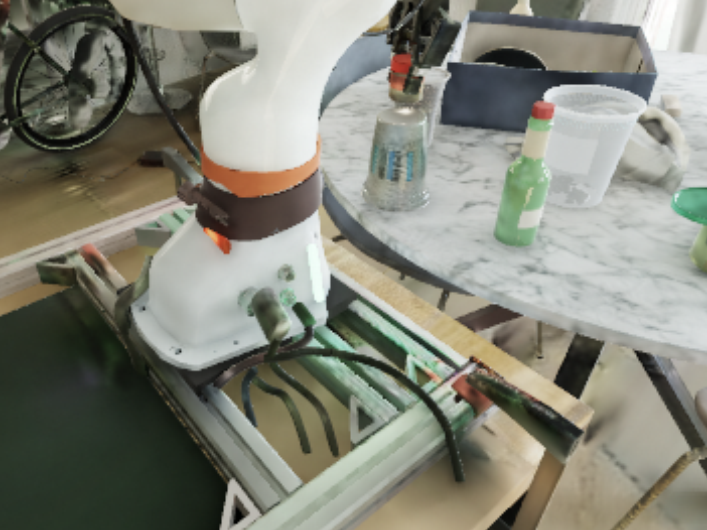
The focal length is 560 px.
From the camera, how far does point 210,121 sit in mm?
471

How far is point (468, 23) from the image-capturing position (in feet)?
3.782

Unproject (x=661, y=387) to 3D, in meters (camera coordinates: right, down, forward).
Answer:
(0.604, 0.243, 1.271)

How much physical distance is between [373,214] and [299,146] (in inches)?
11.79

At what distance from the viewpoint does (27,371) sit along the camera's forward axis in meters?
0.528

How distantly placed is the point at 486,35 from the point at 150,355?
0.962m

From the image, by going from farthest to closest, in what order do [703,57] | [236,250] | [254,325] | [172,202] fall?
[703,57] → [172,202] → [254,325] → [236,250]

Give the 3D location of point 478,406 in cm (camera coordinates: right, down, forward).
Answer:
(10.1, 12.1, 52.1)

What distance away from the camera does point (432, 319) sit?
659 millimetres

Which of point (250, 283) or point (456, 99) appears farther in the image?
point (456, 99)

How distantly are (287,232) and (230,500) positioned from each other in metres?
0.237

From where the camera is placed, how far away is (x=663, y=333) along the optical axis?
62.2 cm

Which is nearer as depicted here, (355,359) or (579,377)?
(355,359)

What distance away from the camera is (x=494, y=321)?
4.172ft

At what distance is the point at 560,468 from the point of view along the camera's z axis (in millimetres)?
488

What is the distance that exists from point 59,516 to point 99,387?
129 millimetres

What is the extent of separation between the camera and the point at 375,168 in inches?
30.31
